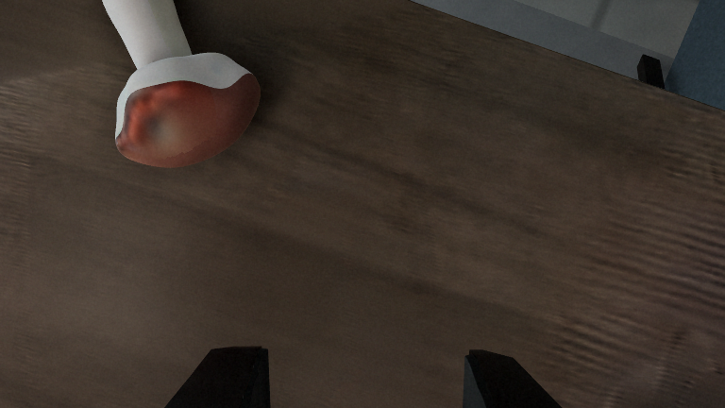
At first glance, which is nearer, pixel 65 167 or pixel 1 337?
pixel 65 167

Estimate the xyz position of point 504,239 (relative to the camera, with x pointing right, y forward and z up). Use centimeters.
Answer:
(6.0, 26.5, -1.5)

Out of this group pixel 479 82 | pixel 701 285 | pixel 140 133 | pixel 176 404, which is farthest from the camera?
pixel 701 285

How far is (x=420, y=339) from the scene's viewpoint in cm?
27.7

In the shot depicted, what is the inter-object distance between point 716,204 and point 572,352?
0.287ft

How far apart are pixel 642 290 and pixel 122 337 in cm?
23.0

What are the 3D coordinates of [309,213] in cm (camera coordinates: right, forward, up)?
(-2.3, 26.3, -0.4)

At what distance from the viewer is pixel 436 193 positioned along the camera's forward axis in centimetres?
26.0

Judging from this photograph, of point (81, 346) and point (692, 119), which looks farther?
point (81, 346)

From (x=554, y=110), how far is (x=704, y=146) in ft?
0.21

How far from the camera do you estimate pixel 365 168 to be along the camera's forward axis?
257 mm

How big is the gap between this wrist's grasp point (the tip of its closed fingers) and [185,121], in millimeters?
107

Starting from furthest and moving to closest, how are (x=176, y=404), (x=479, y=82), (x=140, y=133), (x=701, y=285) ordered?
(x=701, y=285) → (x=479, y=82) → (x=140, y=133) → (x=176, y=404)

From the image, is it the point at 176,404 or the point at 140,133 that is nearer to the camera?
the point at 176,404

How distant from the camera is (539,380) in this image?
0.924ft

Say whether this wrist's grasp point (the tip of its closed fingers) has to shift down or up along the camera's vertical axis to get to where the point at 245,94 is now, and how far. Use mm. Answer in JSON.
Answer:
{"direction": "up", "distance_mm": 85}

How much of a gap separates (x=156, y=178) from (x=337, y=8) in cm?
10.2

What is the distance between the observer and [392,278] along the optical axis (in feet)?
0.89

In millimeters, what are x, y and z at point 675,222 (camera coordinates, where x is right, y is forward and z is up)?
(132, 262, -8)

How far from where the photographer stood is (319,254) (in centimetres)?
26.7

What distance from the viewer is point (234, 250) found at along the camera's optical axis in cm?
26.7

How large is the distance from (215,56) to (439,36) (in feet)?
0.28

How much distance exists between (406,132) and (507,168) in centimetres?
4.4

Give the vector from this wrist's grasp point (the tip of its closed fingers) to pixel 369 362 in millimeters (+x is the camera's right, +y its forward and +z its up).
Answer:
(2, 120, -25)

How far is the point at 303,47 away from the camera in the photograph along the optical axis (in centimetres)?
24.5

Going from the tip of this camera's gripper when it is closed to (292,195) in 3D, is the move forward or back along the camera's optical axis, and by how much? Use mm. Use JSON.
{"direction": "forward", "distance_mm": 100}

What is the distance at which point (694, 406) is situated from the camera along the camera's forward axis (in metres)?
0.28
